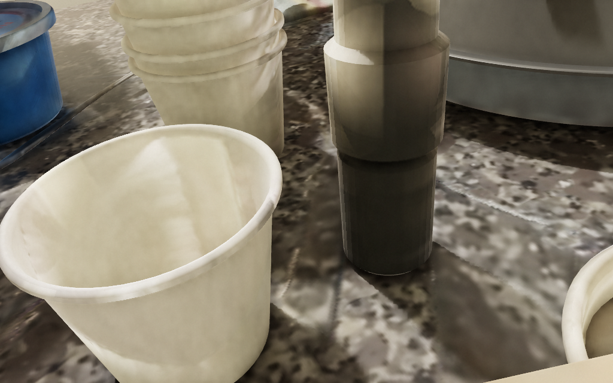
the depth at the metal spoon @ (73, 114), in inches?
9.2

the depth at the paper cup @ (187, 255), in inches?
5.5

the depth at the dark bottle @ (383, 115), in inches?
4.2

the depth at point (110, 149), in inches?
4.7

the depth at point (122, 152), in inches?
4.8

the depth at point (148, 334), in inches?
3.6

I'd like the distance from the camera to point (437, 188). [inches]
6.6

